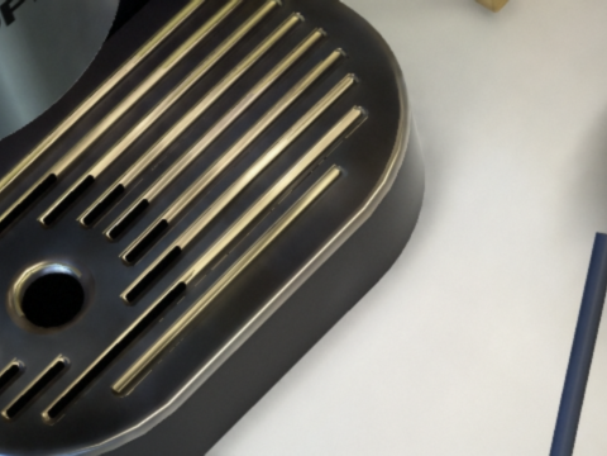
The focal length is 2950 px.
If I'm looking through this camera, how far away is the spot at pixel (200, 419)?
Along the camera's viewing axis, the spot at pixel (200, 419) is 937 millimeters out.
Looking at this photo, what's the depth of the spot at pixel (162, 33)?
Relative to the camera, the spot at pixel (162, 33) sits at a depth of 996 millimeters.
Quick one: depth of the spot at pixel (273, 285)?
The spot at pixel (273, 285) has a depth from the camera of 935 millimeters.
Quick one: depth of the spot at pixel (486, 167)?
The spot at pixel (486, 167) appears at a camera distance of 997 millimeters.
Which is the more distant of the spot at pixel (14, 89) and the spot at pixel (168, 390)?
Ranking the spot at pixel (14, 89) and the spot at pixel (168, 390) by depth, the farther comes out as the spot at pixel (168, 390).
